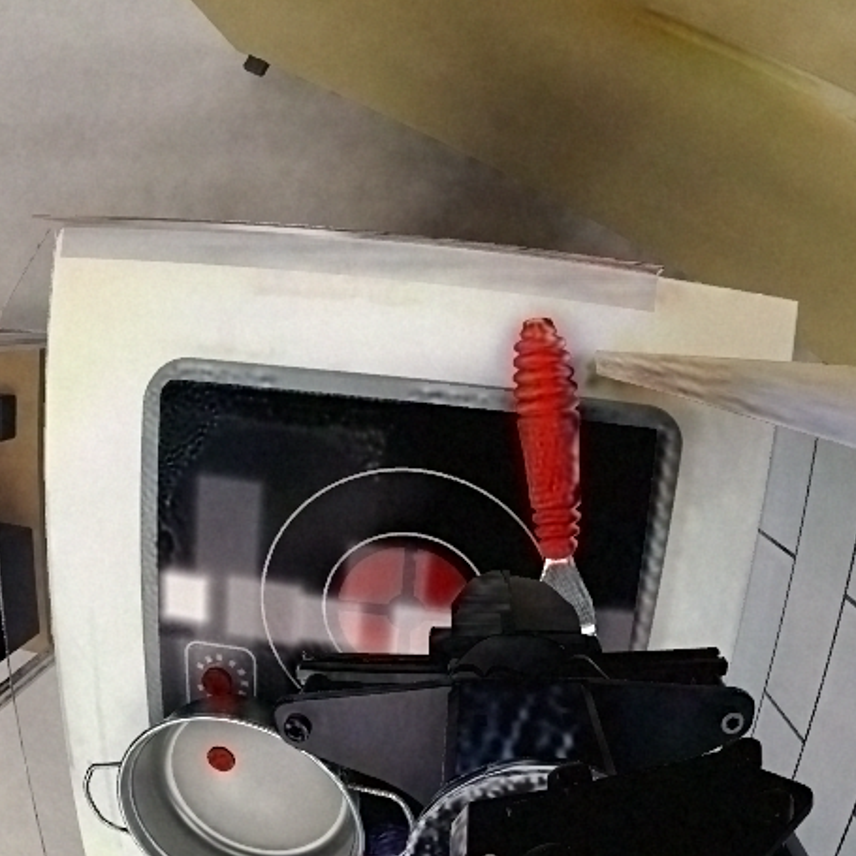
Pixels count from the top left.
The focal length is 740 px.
forward reach from the gripper tips to the point at (318, 610) (cm): 5.3
the point at (318, 610) lateral displacement from the fingertips (cm): 6.7 left
the point at (318, 610) vertical offset from gripper line, gripper frame (cm): 2.2 down
the red fork vertical misalignment, end effector frame (cm): 6.0 up
the red fork L-R distance from jaws (cm): 1.4 right
forward TCP travel left to the silver metal pot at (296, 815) (cm): 5.1
the silver metal pot side-to-side offset from the fingertips (cm): 8.4 left
the point at (254, 578) fingertip range (cm): 10.5
